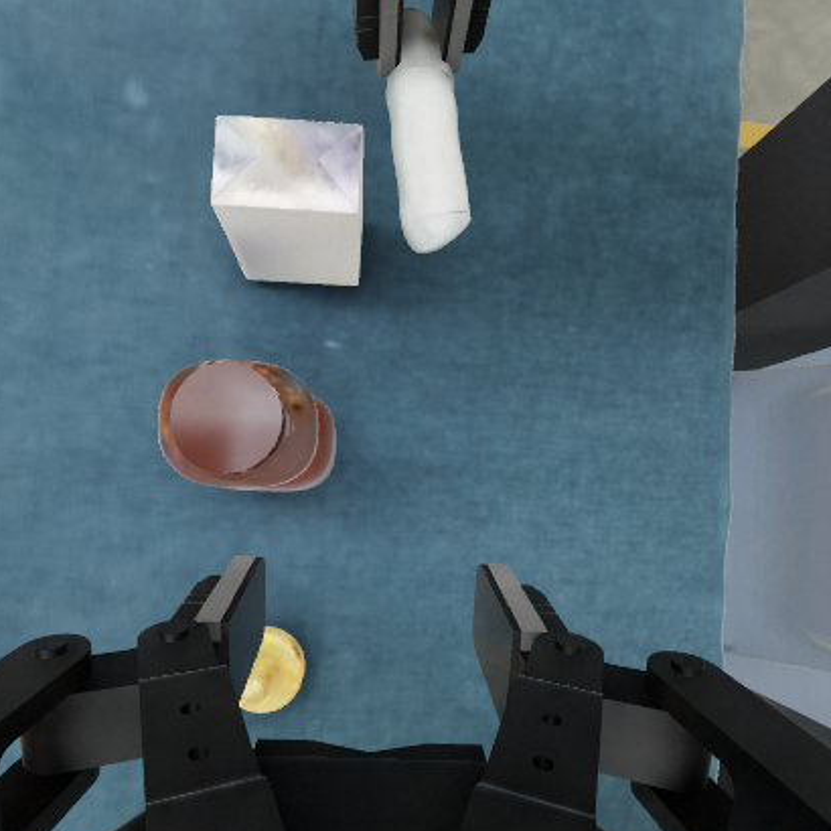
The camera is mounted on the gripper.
The brown squeeze bottle near column 256, row 402 — how wide is it in reality, in inches?
1.8 in
Straight-line distance, the white cylinder near column 416, row 165 to the brown squeeze bottle near column 256, row 402, in inches?
3.6 in
gripper aperture needed for the white cylinder near column 416, row 165, in inches?
0.9 in
What is the maximum extent of the white cylinder near column 416, row 165, in inches?
2.3 in
Work out how far the white cylinder near column 416, row 165 is from the camera's viewpoint. Measure in inches.
7.8 in
Need depth of the brown squeeze bottle near column 256, row 402 from the camera. Measure in inches.
8.0 in
